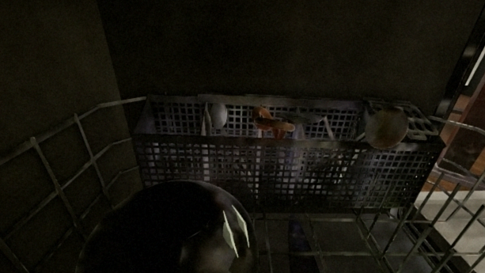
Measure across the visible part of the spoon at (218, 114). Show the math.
Physical span: about 4.4 cm
Edge pixels: (217, 102), (220, 130)
Apparent span = sqrt((220 - 217)^2 + (130 - 102)^2) = 28 px
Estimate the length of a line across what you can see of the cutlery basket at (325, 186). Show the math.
Physical span: about 45.7 cm
Edge pixels: (133, 146), (439, 155)
Apparent span = sqrt((439 - 133)^2 + (155 - 146)^2) = 306 px
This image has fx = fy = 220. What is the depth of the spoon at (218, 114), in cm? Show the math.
Depth = focal length * physical span / apparent span = 220 * 4.4 / 28 = 34.6 cm
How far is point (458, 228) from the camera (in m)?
0.457
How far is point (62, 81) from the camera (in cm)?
24.4
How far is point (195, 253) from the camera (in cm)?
18.6
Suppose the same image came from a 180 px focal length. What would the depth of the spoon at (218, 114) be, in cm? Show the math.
Depth = focal length * physical span / apparent span = 180 * 4.4 / 28 = 28.3 cm
